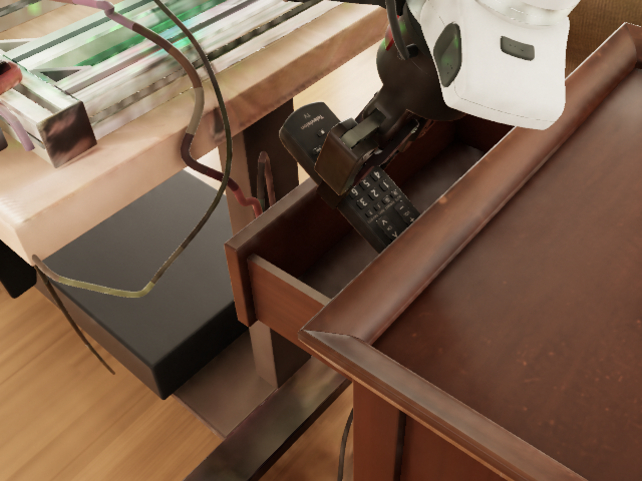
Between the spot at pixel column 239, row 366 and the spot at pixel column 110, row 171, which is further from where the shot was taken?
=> spot at pixel column 239, row 366
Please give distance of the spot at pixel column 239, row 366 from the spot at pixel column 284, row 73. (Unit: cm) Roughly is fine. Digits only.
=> 62
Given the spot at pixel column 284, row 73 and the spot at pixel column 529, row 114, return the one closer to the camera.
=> spot at pixel column 529, row 114
